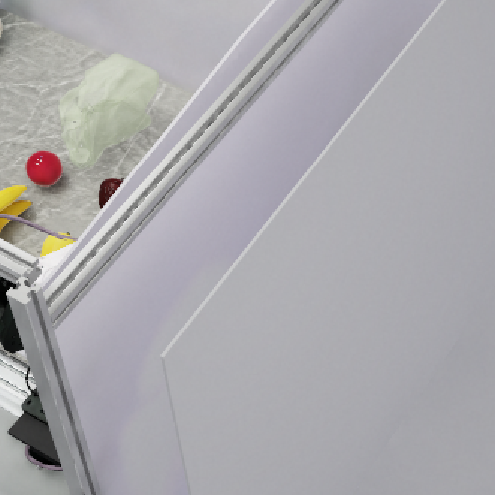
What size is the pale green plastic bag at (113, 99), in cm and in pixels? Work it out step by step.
Real size ≈ 23.2 cm
Edges: (61, 137), (156, 70)
Apparent size = √((156 − 61)² + (137 − 70)²) = 116 px
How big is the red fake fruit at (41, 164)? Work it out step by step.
Real size ≈ 7.3 cm
Edges: (31, 154), (57, 180)
Apparent size = √((57 − 31)² + (180 − 154)²) = 37 px
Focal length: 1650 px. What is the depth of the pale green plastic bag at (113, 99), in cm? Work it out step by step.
Distance from the camera = focal length × real size ÷ apparent size = 1650 × 23.2 ÷ 116 = 330.0 cm
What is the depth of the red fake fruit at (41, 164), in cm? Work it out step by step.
Distance from the camera = focal length × real size ÷ apparent size = 1650 × 7.3 ÷ 37 = 325.5 cm
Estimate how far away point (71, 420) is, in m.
2.10
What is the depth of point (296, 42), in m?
2.19
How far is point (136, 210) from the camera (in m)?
2.02
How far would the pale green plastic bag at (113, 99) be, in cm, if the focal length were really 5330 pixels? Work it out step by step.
Distance from the camera = focal length × real size ÷ apparent size = 5330 × 23.2 ÷ 116 = 1066.0 cm
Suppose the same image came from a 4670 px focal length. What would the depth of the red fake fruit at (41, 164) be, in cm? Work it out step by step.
Distance from the camera = focal length × real size ÷ apparent size = 4670 × 7.3 ÷ 37 = 921.4 cm
